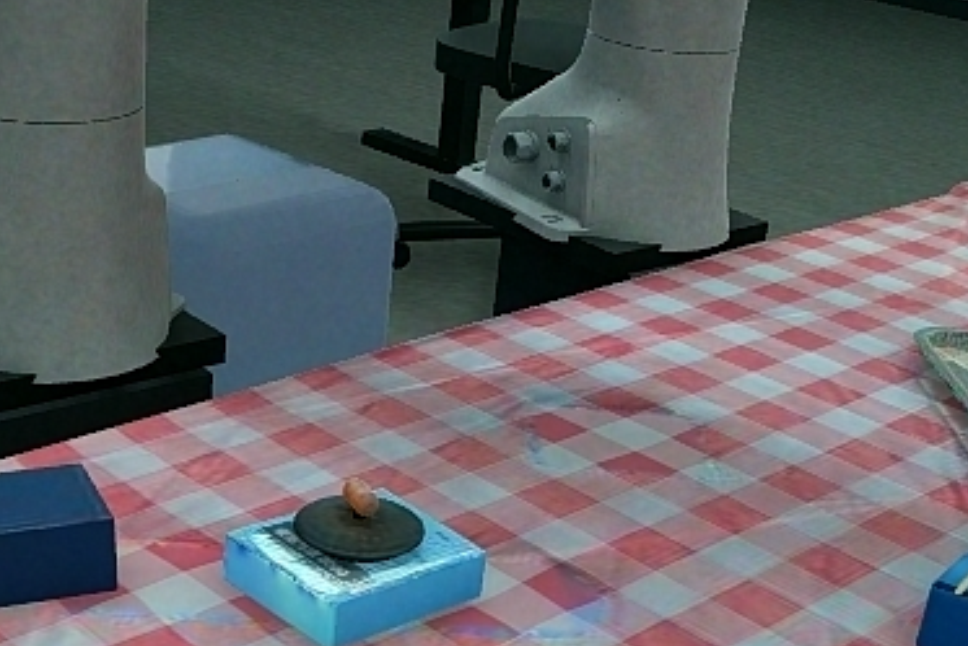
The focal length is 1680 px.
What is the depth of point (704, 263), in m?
1.231
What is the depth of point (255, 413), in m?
0.926
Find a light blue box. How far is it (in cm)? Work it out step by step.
Pixel: (403, 587)
Edge pixels: (252, 599), (464, 538)
Span in pixels = √((464 - 252)² + (599 - 538)²) = 221 px
Real span ≈ 10.0 cm
Depth = focal length × real span / span in pixels = 1680 × 10.0 / 221 = 76.0 cm
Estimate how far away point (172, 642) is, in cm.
70.9
